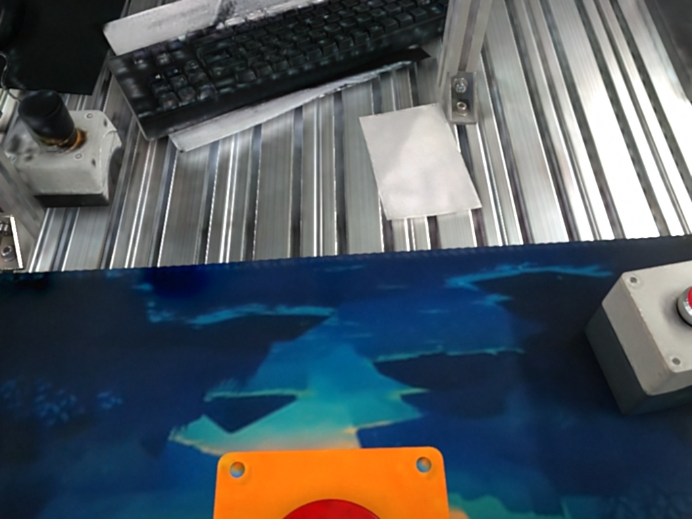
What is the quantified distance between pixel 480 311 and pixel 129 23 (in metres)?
0.490

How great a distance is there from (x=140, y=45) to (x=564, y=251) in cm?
48.4

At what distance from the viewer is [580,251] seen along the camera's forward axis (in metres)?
0.527

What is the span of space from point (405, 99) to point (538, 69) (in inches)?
5.84

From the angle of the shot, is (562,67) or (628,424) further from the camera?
(562,67)

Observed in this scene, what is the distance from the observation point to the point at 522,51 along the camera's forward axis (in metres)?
0.686

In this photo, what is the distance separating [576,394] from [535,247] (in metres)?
0.129

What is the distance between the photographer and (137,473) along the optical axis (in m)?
0.431

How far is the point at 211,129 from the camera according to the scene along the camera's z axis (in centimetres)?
60.2

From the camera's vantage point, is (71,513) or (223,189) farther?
(223,189)

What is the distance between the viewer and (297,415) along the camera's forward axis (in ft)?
1.483

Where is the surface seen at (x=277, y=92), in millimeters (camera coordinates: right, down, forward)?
(-68, -167, 625)

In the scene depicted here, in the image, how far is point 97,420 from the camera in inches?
17.75

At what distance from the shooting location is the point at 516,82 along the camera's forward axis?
2.118ft

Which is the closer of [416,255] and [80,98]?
[416,255]

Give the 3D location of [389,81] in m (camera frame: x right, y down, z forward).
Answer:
(0.045, -0.184, 0.647)

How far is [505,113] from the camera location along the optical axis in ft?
2.036
